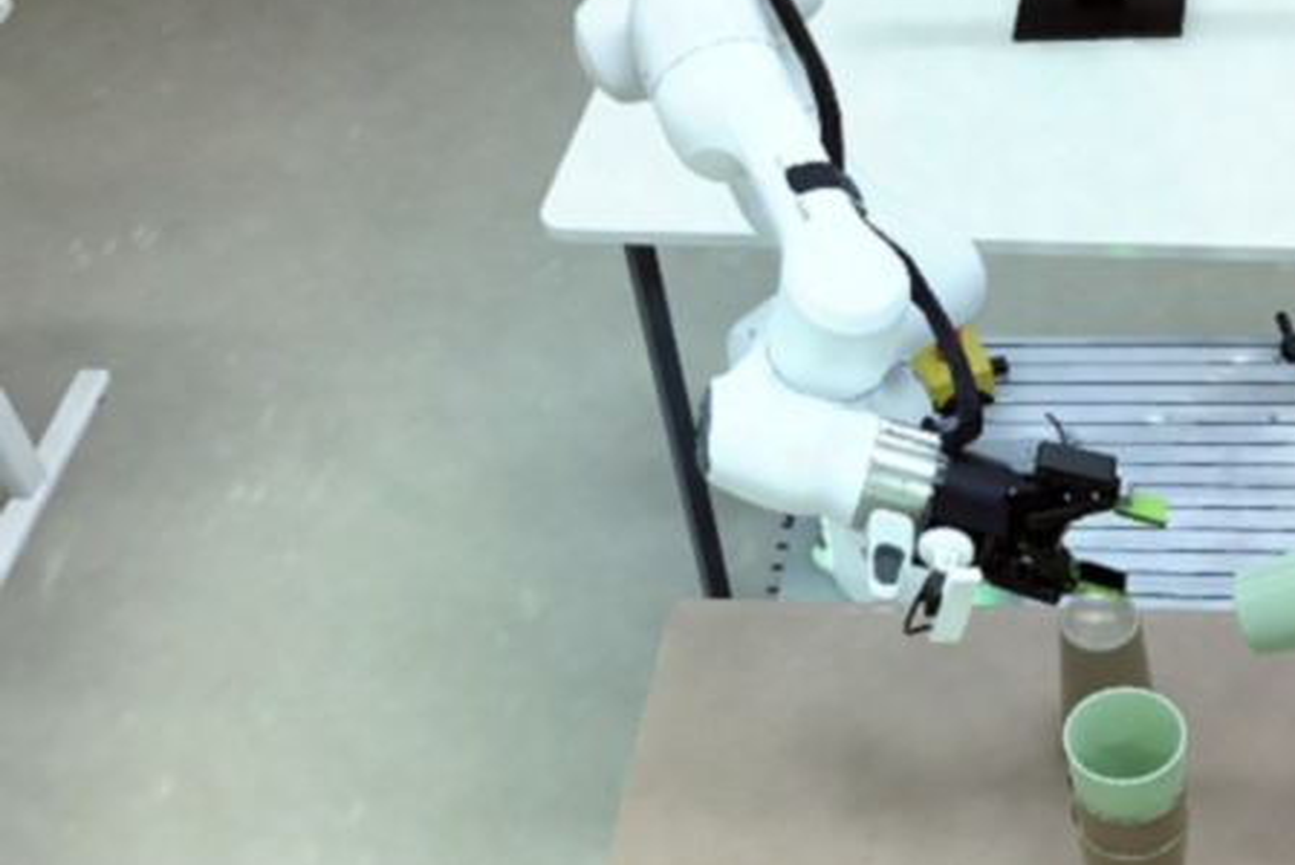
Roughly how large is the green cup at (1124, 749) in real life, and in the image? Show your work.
Physical size ~ 9.9 cm
Edge pixels: (1124, 688), (1124, 818)
Size in pixels = 818 - 688 = 130 px
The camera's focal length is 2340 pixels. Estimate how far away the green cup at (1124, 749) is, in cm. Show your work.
Distance from the camera = focal length * physical size / size in pixels = 2340 * 9.9 / 130 = 178.2 cm
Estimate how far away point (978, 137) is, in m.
2.679
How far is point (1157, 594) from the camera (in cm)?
232.5
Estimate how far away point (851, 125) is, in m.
2.735
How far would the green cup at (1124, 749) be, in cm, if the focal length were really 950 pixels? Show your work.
Distance from the camera = focal length * physical size / size in pixels = 950 * 9.9 / 130 = 72.3 cm
